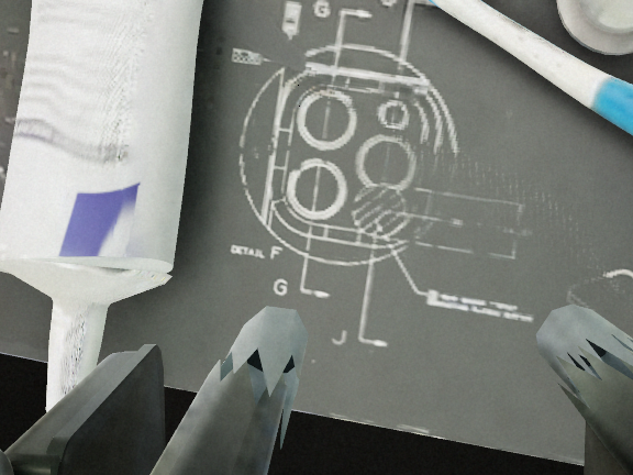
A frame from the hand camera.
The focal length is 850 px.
Query: Tell me how far into the scene pixel (271, 80) sits, measured from the camera. Give it in mm.
Result: 204 millimetres
Query: i need the depth for pixel (306, 385)
Give it in mm.
Result: 205 millimetres
Query: Work out how far pixel (56, 268) is from the camera's viewpoint. Give it in mm.
Result: 169 millimetres
Query: What's the distance from my viewpoint to pixel (387, 337), in mm?
Result: 201 millimetres
Query: How far into the scene is pixel (160, 335), counting from the camera, in mm?
Result: 211 millimetres
Query: Can you tell how far pixel (84, 337) is from the camera, in mm?
Result: 181 millimetres
